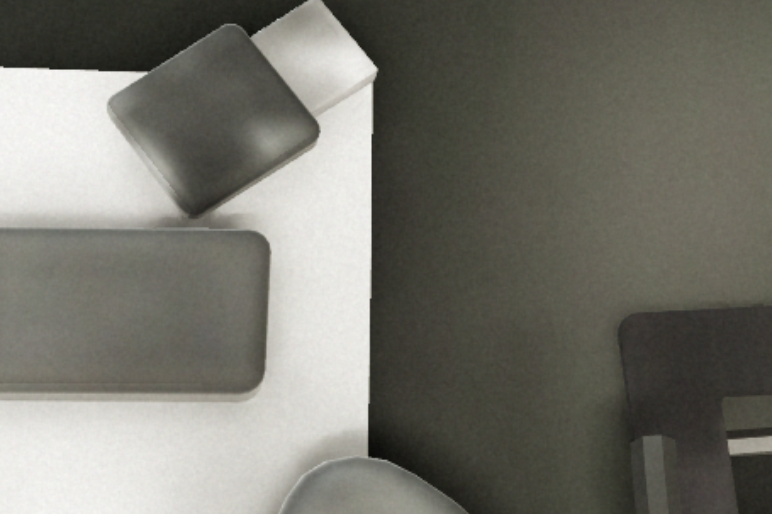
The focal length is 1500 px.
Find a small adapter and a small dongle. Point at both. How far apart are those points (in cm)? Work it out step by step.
Small adapter: pixel (146, 301), depth ~ 19.5 cm
Small dongle: pixel (226, 94), depth ~ 20.7 cm
Difference across the image ~ 3.1 cm
Depth difference = 20.7 - 19.5 = 1.2 cm
Distance = sqrt(difference across the image**2 + depth difference**2) = sqrt(3.1**2 + 1.2**2) = 3.3 cm
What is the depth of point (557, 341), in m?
0.212
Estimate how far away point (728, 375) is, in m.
0.209
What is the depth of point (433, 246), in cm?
21.3
